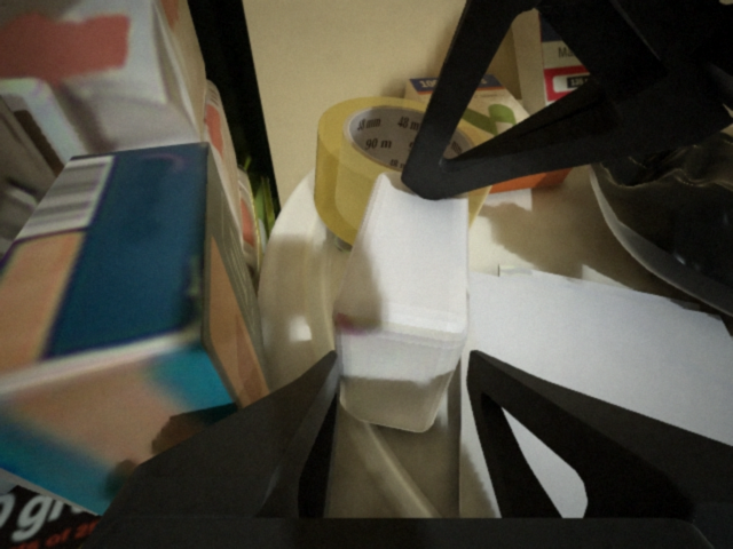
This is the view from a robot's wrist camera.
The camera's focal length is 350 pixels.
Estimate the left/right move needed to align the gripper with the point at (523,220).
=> 96 mm to the right
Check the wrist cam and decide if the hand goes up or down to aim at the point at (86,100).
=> up
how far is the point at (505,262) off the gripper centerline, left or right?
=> 72 mm to the right
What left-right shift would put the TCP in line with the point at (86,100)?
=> 108 mm to the left
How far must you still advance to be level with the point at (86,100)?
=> ~32 mm
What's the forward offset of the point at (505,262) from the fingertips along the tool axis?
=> ~101 mm
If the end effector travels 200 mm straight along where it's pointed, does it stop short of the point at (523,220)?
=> no
